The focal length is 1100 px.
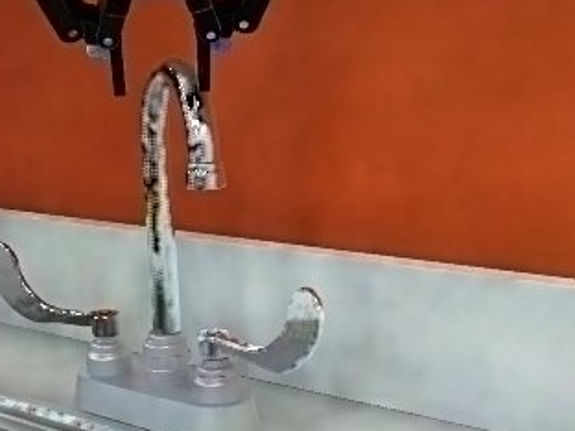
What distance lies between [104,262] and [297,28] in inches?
10.52

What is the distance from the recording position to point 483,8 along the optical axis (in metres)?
0.68

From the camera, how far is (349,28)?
29.11 inches

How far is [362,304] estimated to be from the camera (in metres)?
0.75

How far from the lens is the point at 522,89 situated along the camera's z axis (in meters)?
0.67

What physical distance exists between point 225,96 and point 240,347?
215 millimetres

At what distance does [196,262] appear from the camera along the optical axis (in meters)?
0.84

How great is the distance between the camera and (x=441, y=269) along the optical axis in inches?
27.83

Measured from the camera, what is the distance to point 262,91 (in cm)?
79.3

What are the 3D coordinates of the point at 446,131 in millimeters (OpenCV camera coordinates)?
(102, -53, 707)

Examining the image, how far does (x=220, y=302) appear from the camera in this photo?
2.720 ft

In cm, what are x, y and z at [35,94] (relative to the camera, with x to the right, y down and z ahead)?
(-21.6, -10.3, 94.4)

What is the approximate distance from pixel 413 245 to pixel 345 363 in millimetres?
99

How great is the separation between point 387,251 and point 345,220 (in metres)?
0.04
